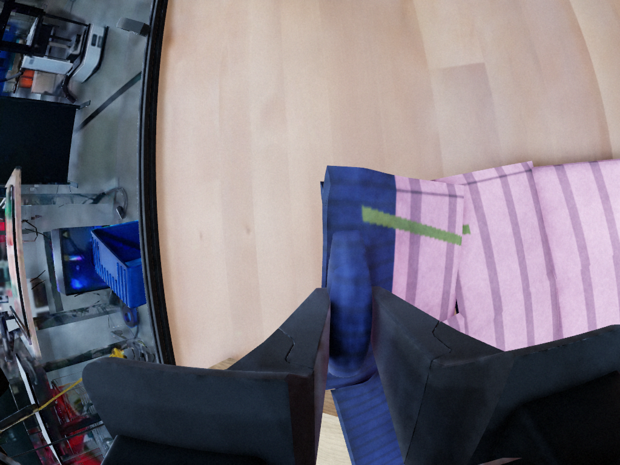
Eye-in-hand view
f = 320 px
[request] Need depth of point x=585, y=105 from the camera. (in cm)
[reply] It's 15.3 cm away.
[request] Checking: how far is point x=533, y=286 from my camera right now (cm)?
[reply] About 16.0 cm from the camera.
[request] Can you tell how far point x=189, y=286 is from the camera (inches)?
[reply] About 14.3 in from the camera.
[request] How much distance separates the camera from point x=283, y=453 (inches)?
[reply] Close to 1.4 in.
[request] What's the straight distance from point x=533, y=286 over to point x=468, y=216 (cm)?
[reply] Close to 6.7 cm.
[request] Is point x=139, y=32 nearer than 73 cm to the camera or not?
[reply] Yes
